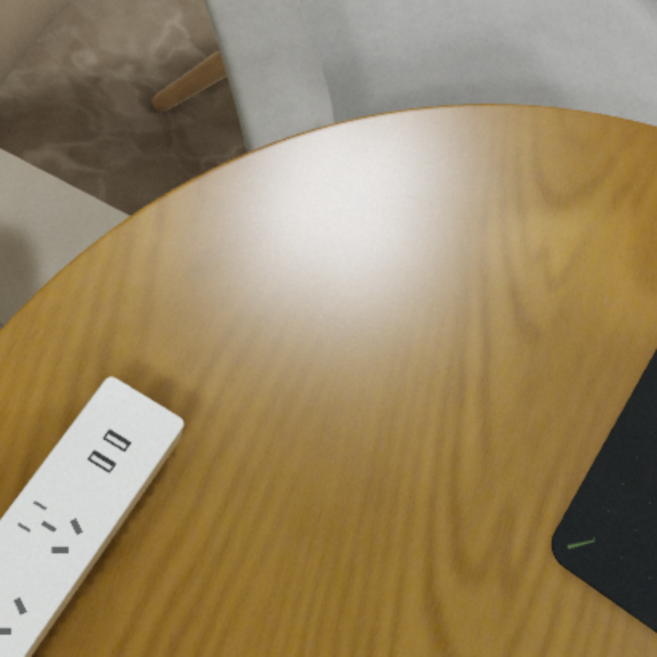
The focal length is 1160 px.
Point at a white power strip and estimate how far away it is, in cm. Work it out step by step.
Location: (23, 547)
Endpoints: (14, 501), (98, 559)
Apparent span = sqrt((98 - 14)^2 + (559 - 501)^2) = 102 px
Physical span ≈ 5.1 cm
Depth = focal length * physical span / apparent span = 1160 * 5.1 / 102 = 58.0 cm
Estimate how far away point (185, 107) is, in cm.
157.7
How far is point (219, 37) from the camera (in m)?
0.908
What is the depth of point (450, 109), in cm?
78.0
